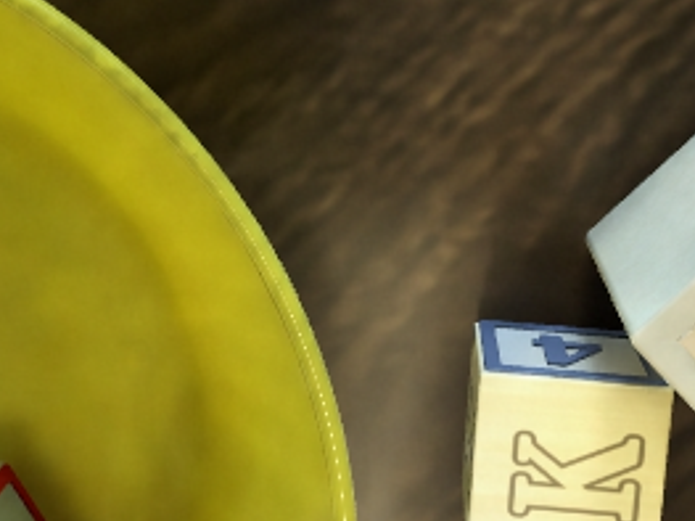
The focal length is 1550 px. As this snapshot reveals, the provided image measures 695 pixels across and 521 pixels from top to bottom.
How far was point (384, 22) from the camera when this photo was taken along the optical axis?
251 mm

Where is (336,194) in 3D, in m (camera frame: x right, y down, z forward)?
(-0.002, -0.011, 0.258)

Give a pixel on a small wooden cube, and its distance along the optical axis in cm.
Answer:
(540, 466), 23.6 cm

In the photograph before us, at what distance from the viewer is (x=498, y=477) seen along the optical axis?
23.6cm

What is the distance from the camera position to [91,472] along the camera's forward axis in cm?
26.6

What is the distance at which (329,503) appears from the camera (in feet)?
0.659

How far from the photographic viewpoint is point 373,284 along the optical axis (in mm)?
261

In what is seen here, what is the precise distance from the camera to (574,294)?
259 mm

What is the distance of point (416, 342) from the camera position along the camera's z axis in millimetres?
263

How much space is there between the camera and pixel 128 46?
0.254m
